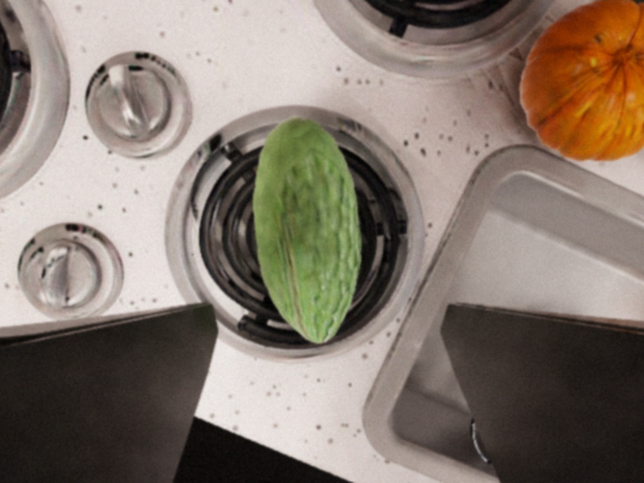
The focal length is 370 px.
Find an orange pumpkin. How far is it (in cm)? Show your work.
Location: (611, 73)
Edge pixels: (607, 0), (607, 160)
Size in the image = 160 − 0 = 160 px
True size ≈ 6.3 cm
Distance from the camera = focal length × true size ÷ size in the image = 370 × 6.3 ÷ 160 = 14.6 cm
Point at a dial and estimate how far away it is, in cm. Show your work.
Location: (70, 280)
Edge pixels: (25, 274), (101, 274)
Size in the image = 101 − 25 = 76 px
True size ≈ 3.6 cm
Distance from the camera = focal length × true size ÷ size in the image = 370 × 3.6 ÷ 76 = 17.5 cm
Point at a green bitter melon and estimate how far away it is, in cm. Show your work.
Location: (299, 268)
Edge pixels: (294, 115), (320, 343)
Size in the image = √((320 − 294)² + (343 − 115)²) = 229 px
True size ≈ 9.2 cm
Distance from the camera = focal length × true size ÷ size in the image = 370 × 9.2 ÷ 229 = 14.9 cm
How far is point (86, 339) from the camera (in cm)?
4.7
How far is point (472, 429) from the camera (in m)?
0.21
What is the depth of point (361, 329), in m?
0.19
